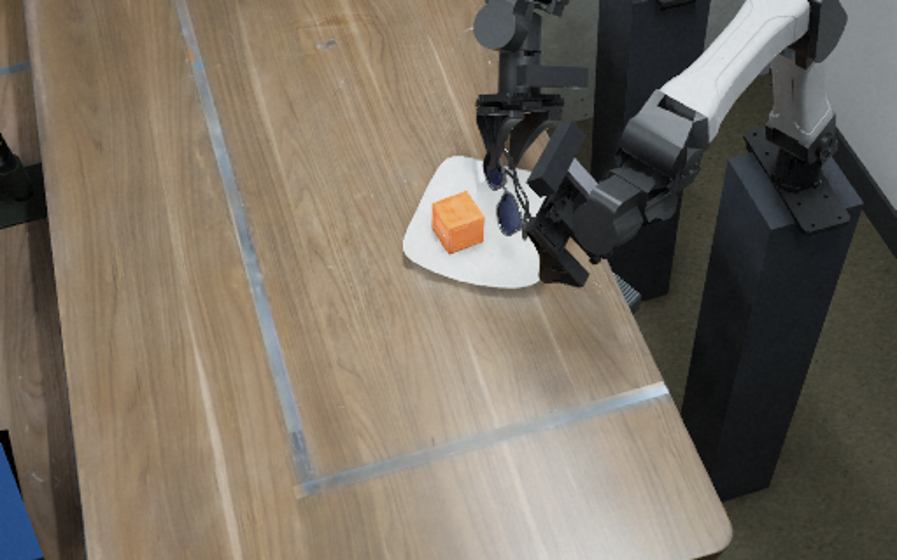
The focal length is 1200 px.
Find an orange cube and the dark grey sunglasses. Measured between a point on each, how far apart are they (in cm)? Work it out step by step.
Orange cube: at (456, 226), depth ≈ 159.8 cm
Dark grey sunglasses: at (514, 216), depth ≈ 158.7 cm
Offset across the image ≈ 7.8 cm
Depth offset = 159.8 - 158.7 = 1.1 cm
Distance = √(offset across the image² + depth offset²) = √(7.8² + 1.1²) = 7.9 cm
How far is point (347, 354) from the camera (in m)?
1.56
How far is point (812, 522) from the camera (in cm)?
230.9
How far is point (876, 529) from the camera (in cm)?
229.2
